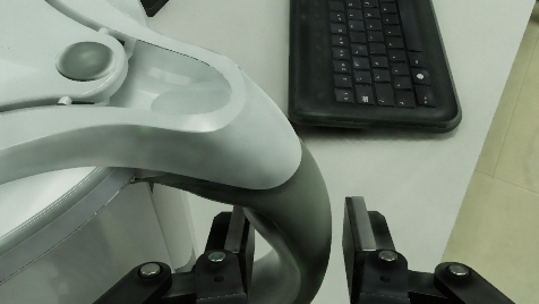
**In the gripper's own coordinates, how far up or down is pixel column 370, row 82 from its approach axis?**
down by 20 mm

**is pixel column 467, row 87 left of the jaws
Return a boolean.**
false

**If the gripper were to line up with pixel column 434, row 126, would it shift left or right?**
right

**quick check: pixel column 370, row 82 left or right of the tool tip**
right

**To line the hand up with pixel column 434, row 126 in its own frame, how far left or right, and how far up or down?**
right by 123 mm, then down by 51 mm

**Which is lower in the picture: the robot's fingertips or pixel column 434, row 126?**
the robot's fingertips

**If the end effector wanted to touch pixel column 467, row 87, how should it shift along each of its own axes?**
right by 170 mm, then down by 33 mm, then forward by 311 mm

